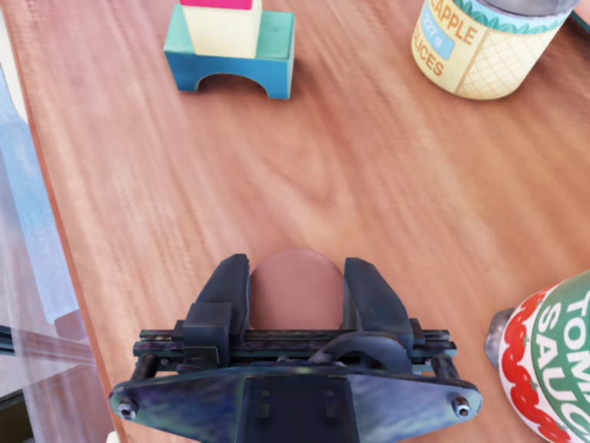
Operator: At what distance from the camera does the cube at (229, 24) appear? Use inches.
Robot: It's 7 in away.
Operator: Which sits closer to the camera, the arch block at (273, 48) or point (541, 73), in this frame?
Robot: It's the arch block at (273, 48).
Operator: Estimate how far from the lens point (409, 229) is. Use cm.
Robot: Roughly 21 cm.
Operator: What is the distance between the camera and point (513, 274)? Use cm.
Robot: 20 cm.
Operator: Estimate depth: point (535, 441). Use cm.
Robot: 18 cm.
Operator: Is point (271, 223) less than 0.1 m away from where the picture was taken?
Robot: No.
